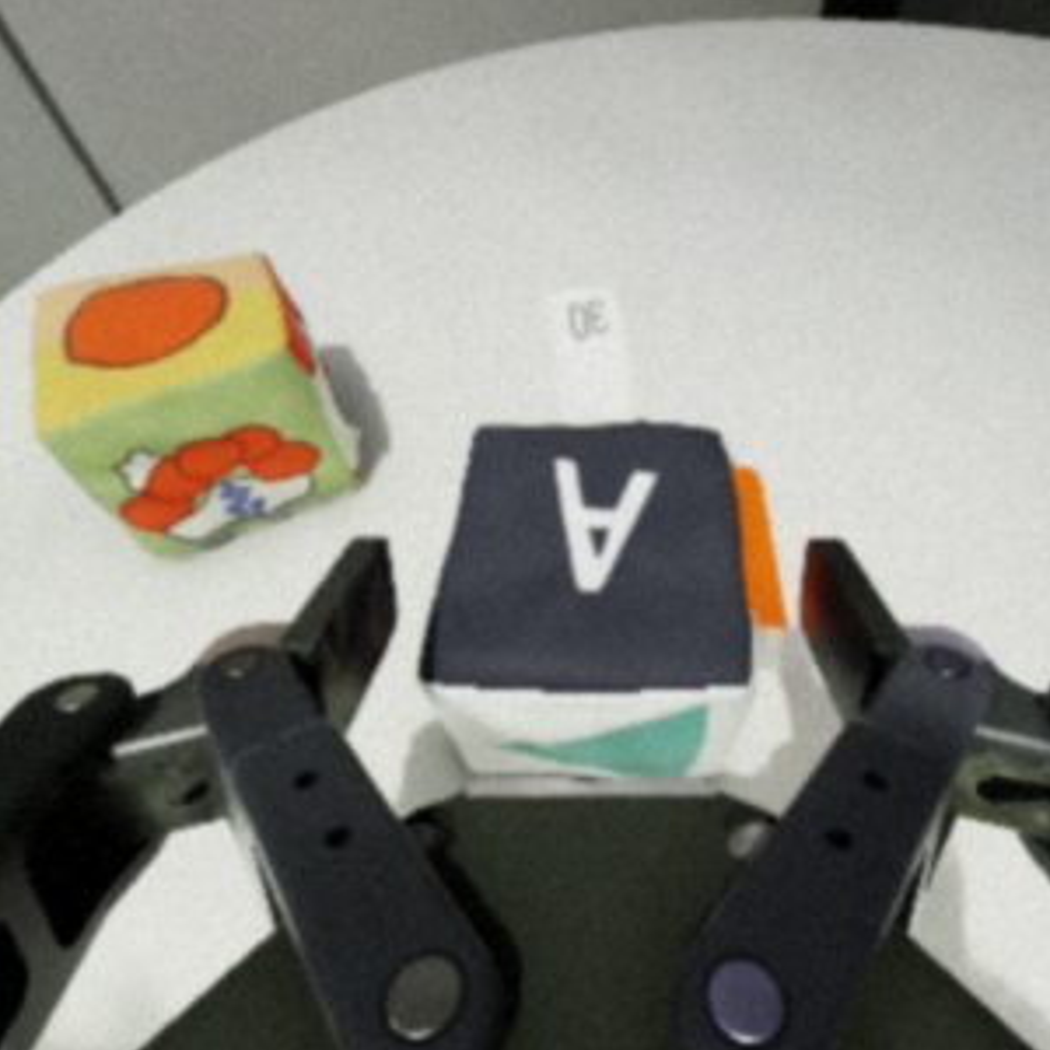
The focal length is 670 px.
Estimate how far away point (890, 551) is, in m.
0.257
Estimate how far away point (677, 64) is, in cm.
53.3
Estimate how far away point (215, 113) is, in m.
0.779
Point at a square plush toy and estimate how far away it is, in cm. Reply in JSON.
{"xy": [663, 540], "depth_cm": 16.5}
